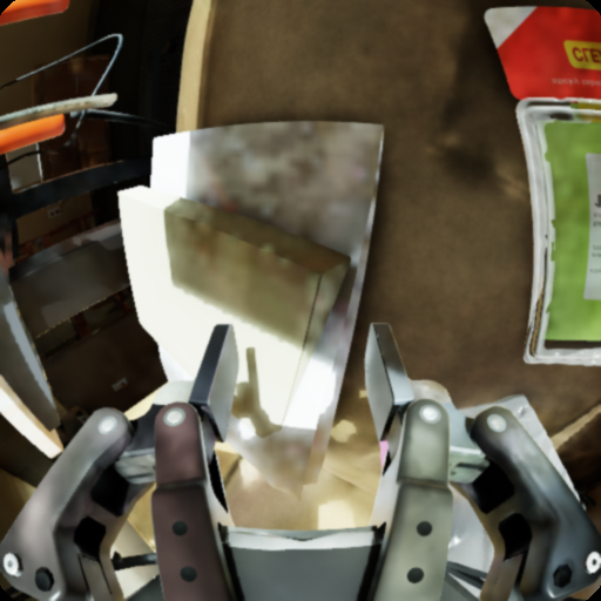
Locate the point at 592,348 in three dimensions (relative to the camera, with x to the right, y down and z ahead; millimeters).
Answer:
(164, 27, 99)

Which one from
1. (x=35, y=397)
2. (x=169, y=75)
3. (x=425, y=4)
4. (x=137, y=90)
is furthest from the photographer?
(x=137, y=90)

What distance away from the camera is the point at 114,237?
28.4cm

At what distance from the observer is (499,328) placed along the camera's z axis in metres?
0.125

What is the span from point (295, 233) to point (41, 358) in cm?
175.0

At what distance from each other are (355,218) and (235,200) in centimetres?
8.5

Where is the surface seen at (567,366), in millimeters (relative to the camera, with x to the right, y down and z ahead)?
(155, 38, 111)

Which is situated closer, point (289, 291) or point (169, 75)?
point (289, 291)

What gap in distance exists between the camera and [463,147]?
11.1 centimetres

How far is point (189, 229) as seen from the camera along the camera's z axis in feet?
0.526

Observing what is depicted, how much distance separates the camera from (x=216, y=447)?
1.231 ft

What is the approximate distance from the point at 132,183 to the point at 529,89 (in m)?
1.708

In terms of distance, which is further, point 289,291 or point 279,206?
point 279,206

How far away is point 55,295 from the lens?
24.3cm

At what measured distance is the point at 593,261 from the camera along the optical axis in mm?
81

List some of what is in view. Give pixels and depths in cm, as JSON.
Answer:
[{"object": "flat beige box", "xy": [193, 274], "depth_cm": 17.7}]

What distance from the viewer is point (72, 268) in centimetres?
25.1

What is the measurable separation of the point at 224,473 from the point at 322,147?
1.342ft
